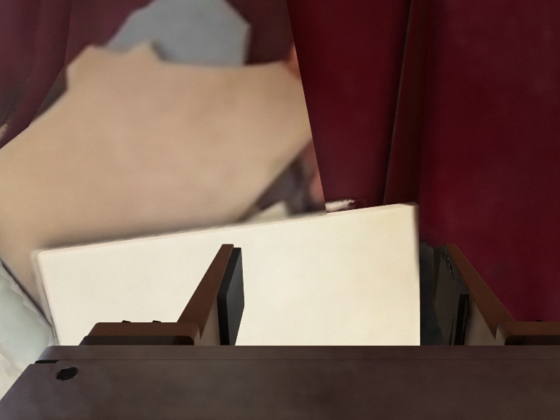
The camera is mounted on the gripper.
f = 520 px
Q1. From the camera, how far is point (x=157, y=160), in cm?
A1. 23

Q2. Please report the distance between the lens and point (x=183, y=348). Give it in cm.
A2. 12

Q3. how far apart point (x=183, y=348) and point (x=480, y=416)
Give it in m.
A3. 0.07

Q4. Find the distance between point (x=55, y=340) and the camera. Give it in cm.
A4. 25

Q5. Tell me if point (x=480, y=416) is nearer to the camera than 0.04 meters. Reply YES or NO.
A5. NO

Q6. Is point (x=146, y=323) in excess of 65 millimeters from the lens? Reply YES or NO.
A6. YES

